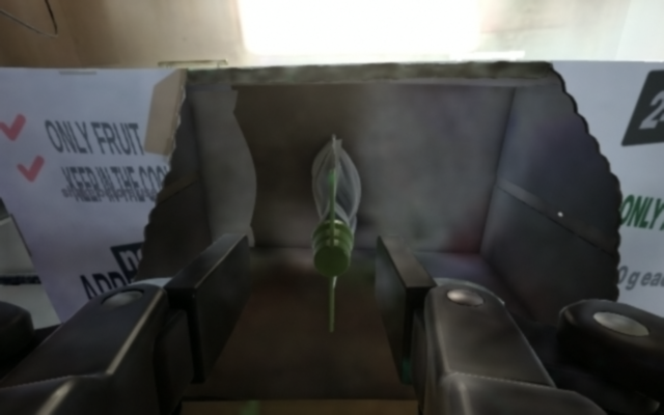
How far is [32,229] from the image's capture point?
0.329 ft

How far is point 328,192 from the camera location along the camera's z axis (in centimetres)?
13.1

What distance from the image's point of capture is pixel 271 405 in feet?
0.391

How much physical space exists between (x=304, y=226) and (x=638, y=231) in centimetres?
19.7

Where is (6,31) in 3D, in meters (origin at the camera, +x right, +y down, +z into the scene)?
(-0.847, -0.458, 0.734)

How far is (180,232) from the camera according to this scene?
0.202 m

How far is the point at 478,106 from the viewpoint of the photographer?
0.205 meters

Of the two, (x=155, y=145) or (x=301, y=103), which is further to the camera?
(x=301, y=103)

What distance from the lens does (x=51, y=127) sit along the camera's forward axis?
8.6 centimetres

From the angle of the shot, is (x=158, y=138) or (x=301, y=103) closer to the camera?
(x=158, y=138)

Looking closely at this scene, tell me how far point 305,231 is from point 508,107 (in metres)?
0.183

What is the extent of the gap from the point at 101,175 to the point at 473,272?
23.6 cm

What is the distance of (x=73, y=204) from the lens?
3.77 inches

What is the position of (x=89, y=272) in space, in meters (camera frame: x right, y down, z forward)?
(-0.092, 0.024, 0.106)

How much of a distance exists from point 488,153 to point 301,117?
0.146m

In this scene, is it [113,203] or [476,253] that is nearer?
[113,203]

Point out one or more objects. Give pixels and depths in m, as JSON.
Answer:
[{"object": "pouch", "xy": [328, 246], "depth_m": 0.099}]

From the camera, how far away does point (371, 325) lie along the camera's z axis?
17.0cm
